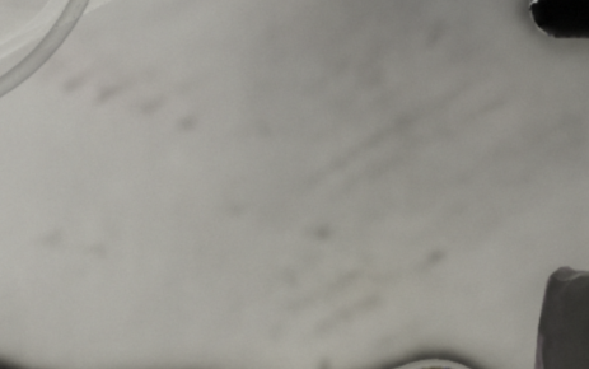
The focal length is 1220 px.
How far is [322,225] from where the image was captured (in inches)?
7.22

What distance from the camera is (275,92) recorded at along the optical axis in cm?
17.9

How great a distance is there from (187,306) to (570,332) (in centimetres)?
10.5

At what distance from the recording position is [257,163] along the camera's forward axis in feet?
0.596

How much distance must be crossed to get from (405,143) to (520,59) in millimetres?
20

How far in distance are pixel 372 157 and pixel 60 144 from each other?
0.155ft

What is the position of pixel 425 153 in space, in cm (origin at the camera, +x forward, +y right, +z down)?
(17.9, 1.9, -0.5)

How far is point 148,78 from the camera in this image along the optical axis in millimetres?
180

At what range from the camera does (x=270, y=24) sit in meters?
0.176

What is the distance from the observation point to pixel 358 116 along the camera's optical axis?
0.586 feet

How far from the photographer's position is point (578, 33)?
0.558 ft

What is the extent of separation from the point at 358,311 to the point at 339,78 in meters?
0.036

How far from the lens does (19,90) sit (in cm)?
18.2

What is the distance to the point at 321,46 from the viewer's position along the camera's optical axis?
0.578 ft

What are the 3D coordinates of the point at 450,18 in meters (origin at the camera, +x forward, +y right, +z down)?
(0.174, 0.022, -0.024)

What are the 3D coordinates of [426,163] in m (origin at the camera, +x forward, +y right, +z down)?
(0.180, 0.019, -0.003)
